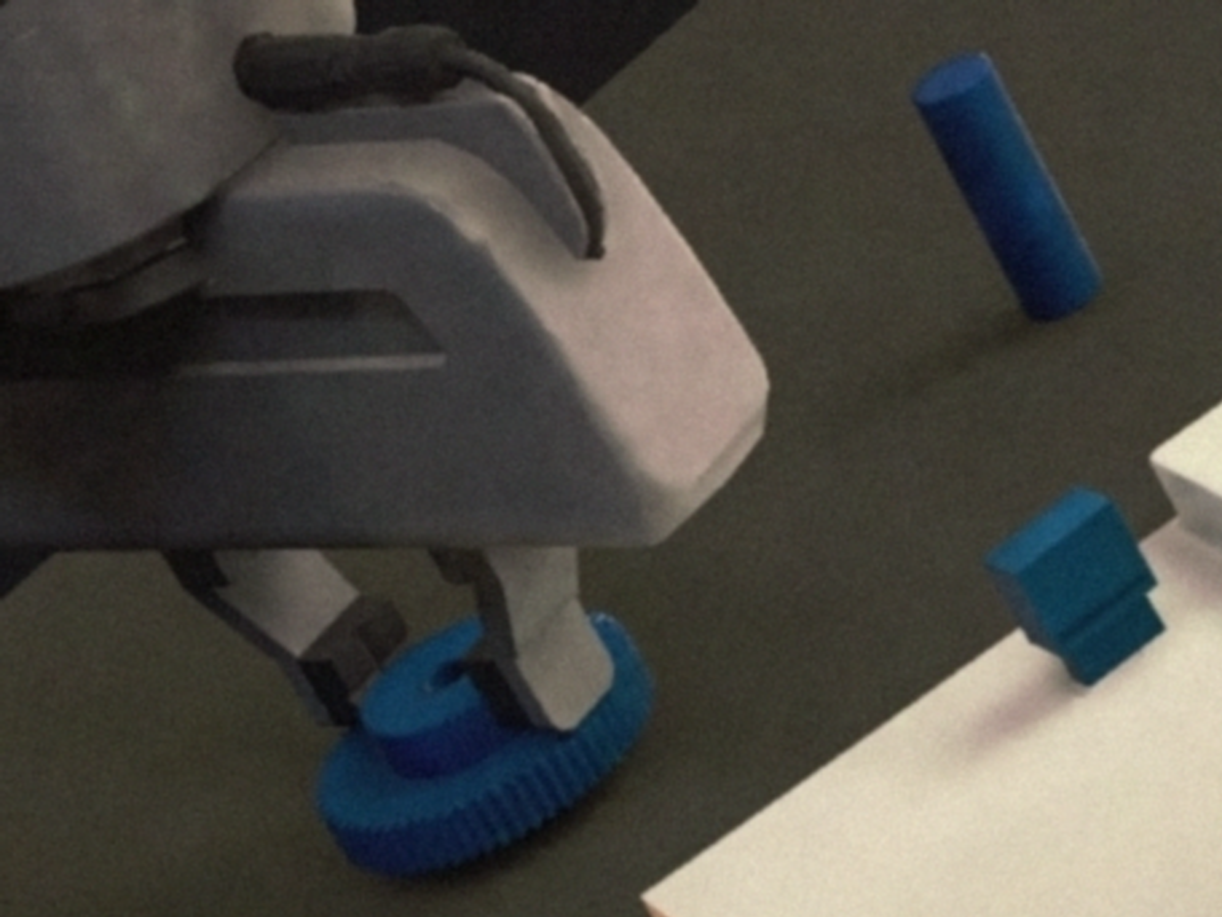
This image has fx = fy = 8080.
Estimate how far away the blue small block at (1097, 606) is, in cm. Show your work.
Physical span ~ 2.8 cm
Edge pixels: (1032, 520), (1133, 653)
Span in pixels = sqrt((1133 - 1032)**2 + (653 - 520)**2) = 167 px
Distance = focal length * physical span / span in pixels = 8080 * 2.8 / 167 = 135.5 cm
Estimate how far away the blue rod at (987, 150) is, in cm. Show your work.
Physical span ~ 5.1 cm
Edge pixels: (940, 61), (1073, 313)
Span in pixels = sqrt((1073 - 940)**2 + (313 - 61)**2) = 285 px
Distance = focal length * physical span / span in pixels = 8080 * 5.1 / 285 = 144.6 cm
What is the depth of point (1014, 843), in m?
1.294
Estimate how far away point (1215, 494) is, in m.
1.329
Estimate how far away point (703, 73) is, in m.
1.621
